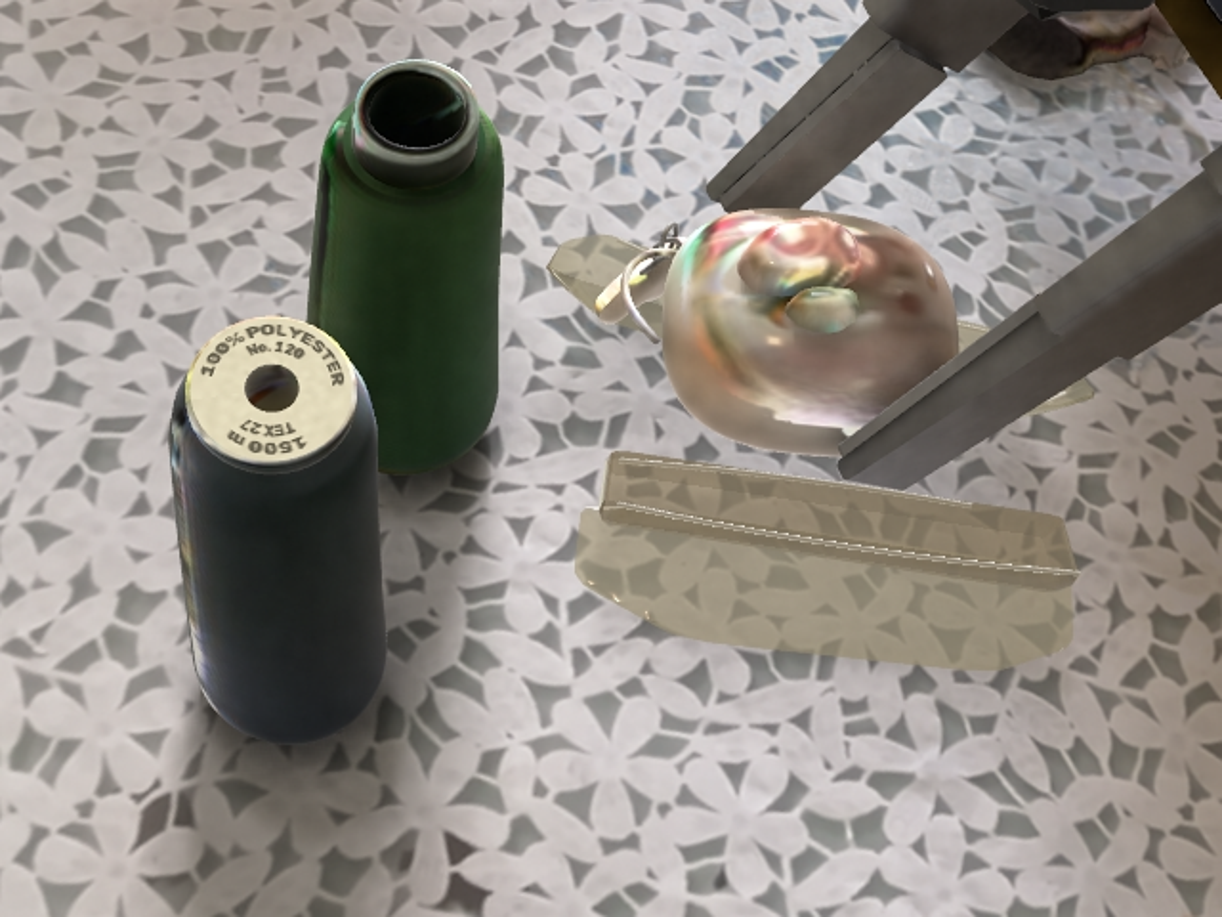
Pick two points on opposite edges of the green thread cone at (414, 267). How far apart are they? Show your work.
Actual size ≈ 4.1 cm
Edges: (311, 264), (499, 270)
Size in pixels = sqrt((499 - 311)^2 + (270 - 264)^2) = 188 px
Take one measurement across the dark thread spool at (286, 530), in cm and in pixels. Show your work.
Actual size ≈ 3.7 cm
Edges: (177, 535), (379, 526)
Size in pixels = sqrt((379 - 177)^2 + (535 - 526)^2) = 202 px
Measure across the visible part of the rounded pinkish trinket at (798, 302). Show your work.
Actual size ≈ 5.5 cm
Edges: (687, 410), (881, 223)
Size in pixels = sqrt((881 - 687)^2 + (410 - 223)^2) = 269 px
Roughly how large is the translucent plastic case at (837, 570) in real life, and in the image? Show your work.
Actual size ≈ 12.9 cm
Edges: (578, 533), (1072, 605)
Size in pixels = sqrt((1072 - 578)^2 + (605 - 533)^2) = 499 px
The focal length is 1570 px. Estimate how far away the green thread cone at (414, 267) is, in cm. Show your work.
Distance = focal length * actual size / size in pixels = 1570 * 4.1 / 188 = 34.2 cm
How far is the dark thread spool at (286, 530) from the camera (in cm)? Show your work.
Distance = focal length * actual size / size in pixels = 1570 * 3.7 / 202 = 28.8 cm
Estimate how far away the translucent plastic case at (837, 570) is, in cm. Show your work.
Distance = focal length * actual size / size in pixels = 1570 * 12.9 / 499 = 40.6 cm
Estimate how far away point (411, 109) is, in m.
0.329
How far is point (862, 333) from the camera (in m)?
0.294
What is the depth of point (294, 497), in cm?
26.5
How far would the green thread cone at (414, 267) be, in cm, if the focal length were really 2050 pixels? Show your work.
Distance = focal length * actual size / size in pixels = 2050 * 4.1 / 188 = 44.7 cm
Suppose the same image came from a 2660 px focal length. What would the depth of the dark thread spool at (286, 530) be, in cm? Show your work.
Distance = focal length * actual size / size in pixels = 2660 * 3.7 / 202 = 48.7 cm
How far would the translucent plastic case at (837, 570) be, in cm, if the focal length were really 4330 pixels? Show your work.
Distance = focal length * actual size / size in pixels = 4330 * 12.9 / 499 = 111.9 cm
